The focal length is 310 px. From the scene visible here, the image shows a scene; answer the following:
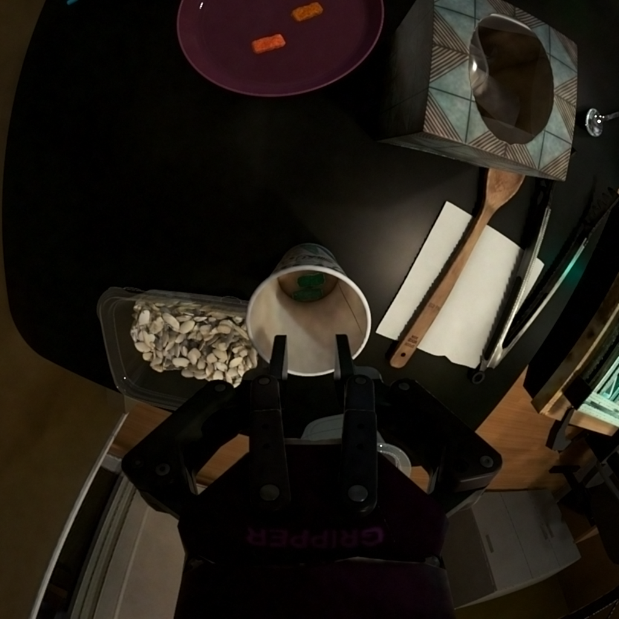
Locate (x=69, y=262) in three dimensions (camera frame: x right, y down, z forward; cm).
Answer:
(-30.3, -6.0, 31.1)

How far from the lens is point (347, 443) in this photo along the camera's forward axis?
3.75 inches

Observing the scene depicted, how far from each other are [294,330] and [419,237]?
0.16m

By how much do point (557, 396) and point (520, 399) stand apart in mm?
1398

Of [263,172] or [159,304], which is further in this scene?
[159,304]

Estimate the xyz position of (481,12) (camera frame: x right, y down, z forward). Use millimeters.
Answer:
(100, -174, 102)

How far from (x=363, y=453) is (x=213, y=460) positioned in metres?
1.84

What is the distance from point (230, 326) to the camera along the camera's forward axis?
311 millimetres

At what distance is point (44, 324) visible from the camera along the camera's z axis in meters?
0.35

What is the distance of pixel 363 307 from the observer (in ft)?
0.71

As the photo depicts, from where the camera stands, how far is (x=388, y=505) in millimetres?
80

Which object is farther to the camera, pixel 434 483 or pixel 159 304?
pixel 159 304

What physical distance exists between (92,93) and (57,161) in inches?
3.57

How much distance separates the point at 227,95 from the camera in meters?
0.24

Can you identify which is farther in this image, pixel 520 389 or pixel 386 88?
pixel 520 389

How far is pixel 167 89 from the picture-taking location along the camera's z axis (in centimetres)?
23.0

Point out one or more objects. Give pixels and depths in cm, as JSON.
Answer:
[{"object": "brown wooden spoon", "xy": [495, 193], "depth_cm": 26.6}]

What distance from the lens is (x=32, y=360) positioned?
440 mm
